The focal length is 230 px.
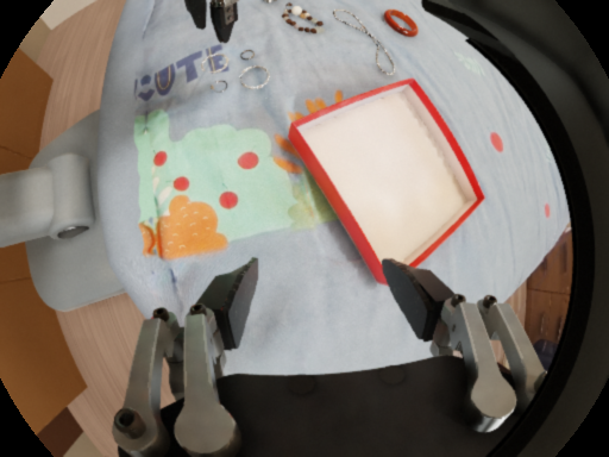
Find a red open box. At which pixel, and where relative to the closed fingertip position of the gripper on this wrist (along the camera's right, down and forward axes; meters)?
(364, 168), offset (0.064, -0.093, 0.136)

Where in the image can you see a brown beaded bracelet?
(308,17)

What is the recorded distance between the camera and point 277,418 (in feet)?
0.113

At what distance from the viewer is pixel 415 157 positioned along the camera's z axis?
28.8 cm

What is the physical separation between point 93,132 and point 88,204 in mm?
226

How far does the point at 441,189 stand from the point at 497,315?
0.292m

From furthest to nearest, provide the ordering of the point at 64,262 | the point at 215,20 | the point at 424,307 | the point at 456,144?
the point at 64,262 > the point at 456,144 > the point at 215,20 > the point at 424,307

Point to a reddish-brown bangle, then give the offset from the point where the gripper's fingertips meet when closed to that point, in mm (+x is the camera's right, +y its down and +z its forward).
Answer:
[390, 22], offset (149, -399, 153)

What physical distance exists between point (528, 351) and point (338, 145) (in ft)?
0.891

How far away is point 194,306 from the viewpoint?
0.221 ft

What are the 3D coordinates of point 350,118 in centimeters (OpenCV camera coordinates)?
(5.9, -14.2, 27.6)

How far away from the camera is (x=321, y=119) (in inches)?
10.12

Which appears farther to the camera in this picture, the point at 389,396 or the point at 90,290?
the point at 90,290

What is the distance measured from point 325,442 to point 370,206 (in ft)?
0.857

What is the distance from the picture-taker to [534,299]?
955 mm

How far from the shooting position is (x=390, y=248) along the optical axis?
27.2 centimetres

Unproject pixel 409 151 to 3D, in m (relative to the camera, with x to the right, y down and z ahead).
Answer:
(0.145, -0.105, 0.287)

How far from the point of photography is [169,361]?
0.206 feet

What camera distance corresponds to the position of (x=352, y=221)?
0.233 meters

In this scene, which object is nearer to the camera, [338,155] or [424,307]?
[424,307]
